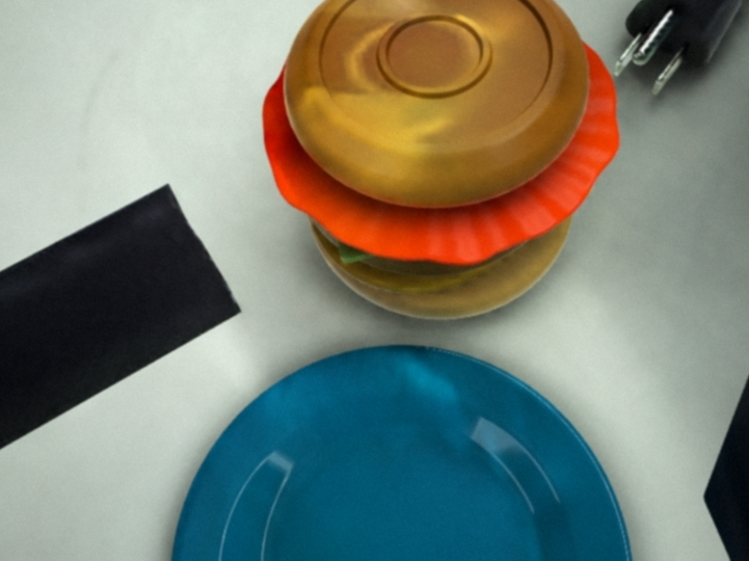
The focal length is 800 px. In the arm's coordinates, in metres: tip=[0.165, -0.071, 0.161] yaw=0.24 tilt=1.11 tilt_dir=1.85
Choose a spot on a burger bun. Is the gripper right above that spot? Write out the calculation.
Burger bun: at (410, 47)
Where the gripper would land: (383, 518)
Error right in the picture ~ 0.011 m
Error up in the picture ~ 0.083 m
Picture right, in the arm's axes = (cos(yaw), sin(yaw)) = (cos(0.24), sin(0.24)) = (0.971, 0.238)
Picture up, in the arm's axes = (-sin(yaw), cos(yaw)) = (-0.238, 0.971)
Move = error right * picture right + error up * picture up = 0.011 * (0.971, 0.238) + 0.083 * (-0.238, 0.971) = (-0.009, 0.083) m
Goal = tip + move = (0.165, -0.071) + (-0.009, 0.083) = (0.156, 0.012) m
Distance to move = sqrt((-0.009)**2 + 0.083**2) = 0.083 m
Lined up (within 0.02 m)? 0.083 >= 0.02, so no
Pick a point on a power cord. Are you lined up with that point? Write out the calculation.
Power cord: at (671, 12)
Where the gripper would land: (383, 518)
Error right in the picture ~ 0.084 m
Error up in the picture ~ 0.133 m
Picture right, in the arm's axes = (cos(yaw), sin(yaw)) = (cos(0.24), sin(0.24)) = (0.971, 0.238)
Picture up, in the arm's axes = (-sin(yaw), cos(yaw)) = (-0.238, 0.971)
Move = error right * picture right + error up * picture up = 0.084 * (0.971, 0.238) + 0.133 * (-0.238, 0.971) = (0.050, 0.149) m
Goal = tip + move = (0.165, -0.071) + (0.050, 0.149) = (0.215, 0.078) m
Distance to move = sqrt(0.050**2 + 0.149**2) = 0.157 m
Lined up (within 0.02 m)? 0.157 >= 0.02, so no
